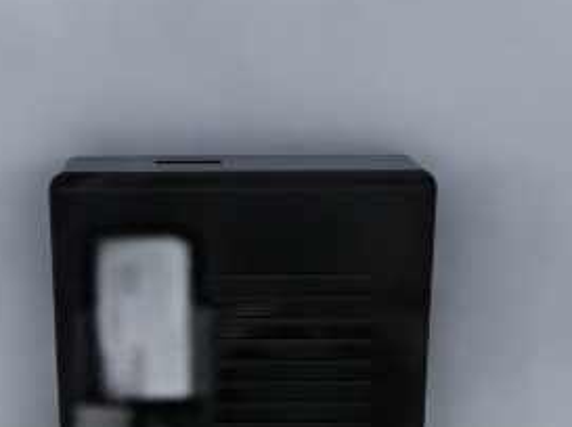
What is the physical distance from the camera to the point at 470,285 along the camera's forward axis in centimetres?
20.8

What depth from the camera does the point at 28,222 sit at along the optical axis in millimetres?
196

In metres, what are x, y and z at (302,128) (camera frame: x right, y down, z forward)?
(0.003, -0.017, 0.197)

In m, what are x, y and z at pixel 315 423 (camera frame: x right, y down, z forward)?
(0.005, 0.040, 0.187)

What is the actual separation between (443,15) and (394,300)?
5.7cm

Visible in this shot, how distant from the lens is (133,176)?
6.87 inches

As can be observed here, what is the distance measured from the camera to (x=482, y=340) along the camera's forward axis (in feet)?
0.693

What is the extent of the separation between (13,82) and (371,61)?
7.0cm

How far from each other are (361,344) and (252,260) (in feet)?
0.085

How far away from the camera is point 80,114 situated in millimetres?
192

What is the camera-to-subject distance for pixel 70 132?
19.3 centimetres

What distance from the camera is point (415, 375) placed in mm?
187

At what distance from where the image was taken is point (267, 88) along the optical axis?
194mm

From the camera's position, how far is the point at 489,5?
0.638 feet

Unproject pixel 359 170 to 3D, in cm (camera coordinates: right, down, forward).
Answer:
(1.3, -0.8, 17.9)
